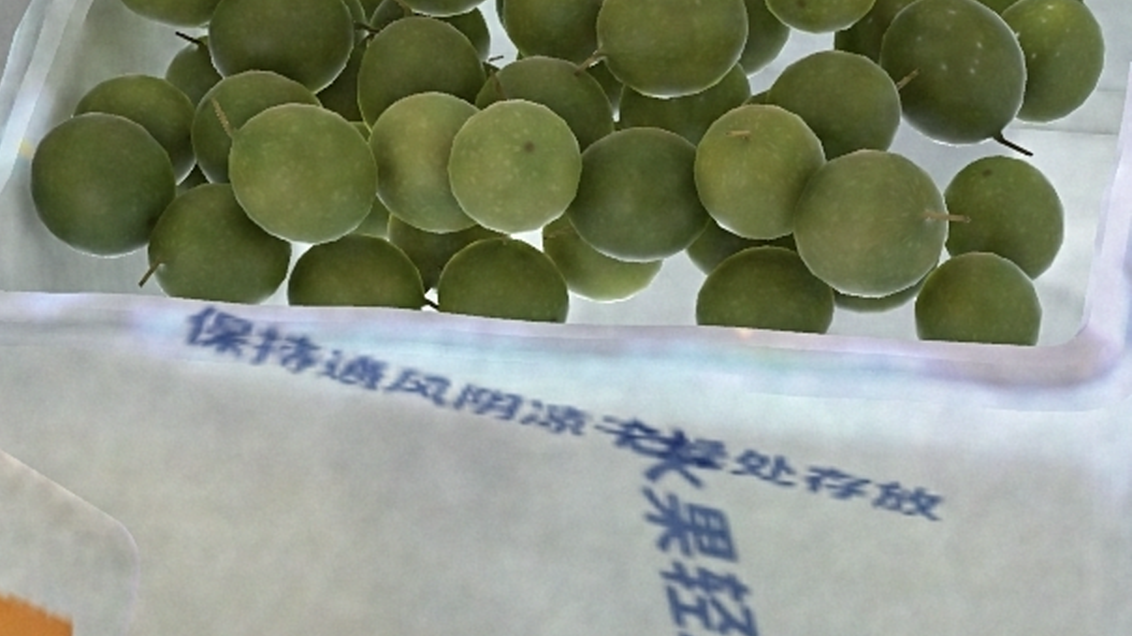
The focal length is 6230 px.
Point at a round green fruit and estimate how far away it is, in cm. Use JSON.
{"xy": [743, 199], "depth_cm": 235.1}
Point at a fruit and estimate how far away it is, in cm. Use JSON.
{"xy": [433, 180], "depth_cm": 239.8}
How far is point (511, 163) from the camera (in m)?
2.351
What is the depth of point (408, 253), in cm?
245.5
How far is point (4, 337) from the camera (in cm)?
237.0
